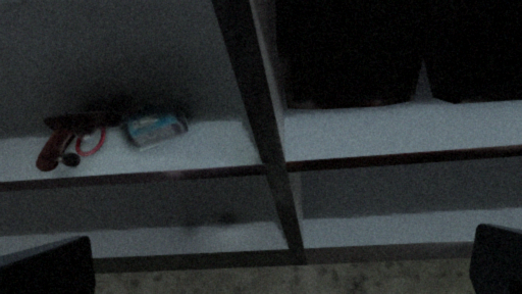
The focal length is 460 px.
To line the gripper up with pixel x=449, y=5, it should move 17.4 centimeters to the right and 4.6 centimeters up.
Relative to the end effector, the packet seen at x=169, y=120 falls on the left.
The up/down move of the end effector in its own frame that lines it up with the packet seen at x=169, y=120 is 8.5 centimeters down.
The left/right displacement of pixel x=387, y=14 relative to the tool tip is 12.0 centimeters to the right.
